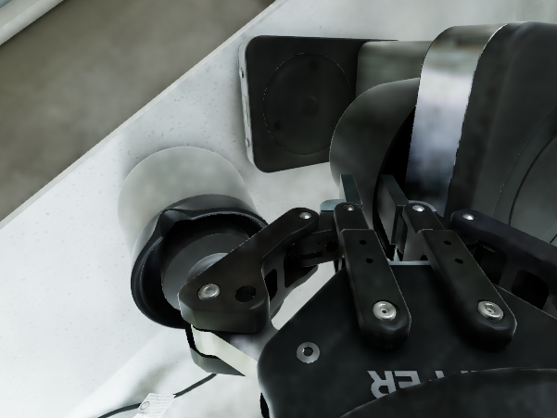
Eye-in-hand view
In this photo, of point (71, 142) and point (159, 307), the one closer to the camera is point (159, 307).
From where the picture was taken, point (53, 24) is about 427 mm away.
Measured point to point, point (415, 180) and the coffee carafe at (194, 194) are 210 mm apart.
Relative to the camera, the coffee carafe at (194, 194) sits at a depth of 299 mm.
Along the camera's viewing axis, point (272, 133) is 403 mm out.
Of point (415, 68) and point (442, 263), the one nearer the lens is point (442, 263).
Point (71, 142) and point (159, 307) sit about 334 mm from each other.
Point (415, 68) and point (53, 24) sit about 471 mm from each other.
